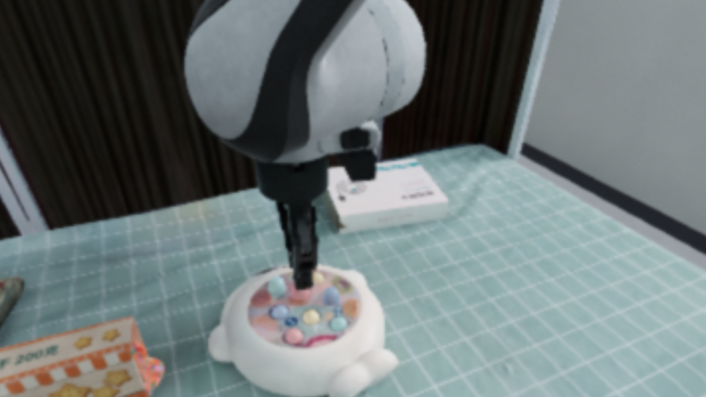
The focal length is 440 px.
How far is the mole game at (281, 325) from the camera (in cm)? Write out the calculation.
Physical span ≈ 20.6 cm
Endpoints: (222, 315), (384, 344)
Span in the image = sqrt((384 - 222)^2 + (344 - 315)^2) = 165 px
Depth = focal length * physical span / span in the image = 440 * 20.6 / 165 = 54.9 cm
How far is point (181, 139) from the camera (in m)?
0.897
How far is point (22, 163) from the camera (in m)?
0.833
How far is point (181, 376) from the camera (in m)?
0.514
